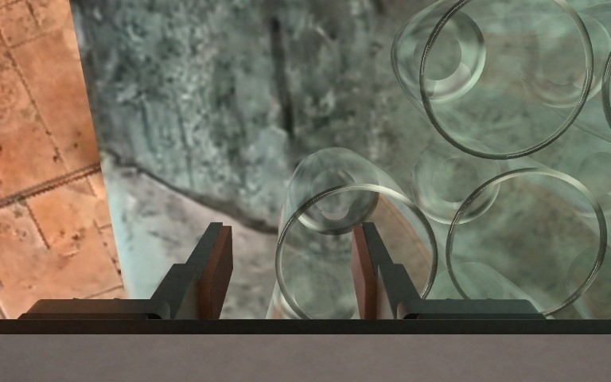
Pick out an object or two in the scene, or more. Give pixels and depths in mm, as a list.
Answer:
- clear glass container (517,52): 285 mm

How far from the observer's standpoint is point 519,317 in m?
0.117

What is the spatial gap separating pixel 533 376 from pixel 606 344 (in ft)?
0.056

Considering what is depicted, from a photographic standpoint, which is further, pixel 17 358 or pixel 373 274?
pixel 373 274

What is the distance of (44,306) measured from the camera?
0.121 meters

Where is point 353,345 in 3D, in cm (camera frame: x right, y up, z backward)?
(0.7, -2.4, -10.1)

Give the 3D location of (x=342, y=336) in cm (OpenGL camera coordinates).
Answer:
(0.6, -2.3, -10.4)

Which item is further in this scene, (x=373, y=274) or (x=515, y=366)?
(x=373, y=274)

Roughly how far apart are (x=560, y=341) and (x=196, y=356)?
0.057 metres

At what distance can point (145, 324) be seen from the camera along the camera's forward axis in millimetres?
108

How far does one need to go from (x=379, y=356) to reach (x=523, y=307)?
0.124 ft

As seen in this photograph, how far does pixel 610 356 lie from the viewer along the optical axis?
0.098 meters

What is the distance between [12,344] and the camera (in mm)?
101

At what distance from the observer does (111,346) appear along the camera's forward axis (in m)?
0.100

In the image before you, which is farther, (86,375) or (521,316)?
(521,316)

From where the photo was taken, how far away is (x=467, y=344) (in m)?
0.101

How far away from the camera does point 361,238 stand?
0.627ft

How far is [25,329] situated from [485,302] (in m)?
0.082
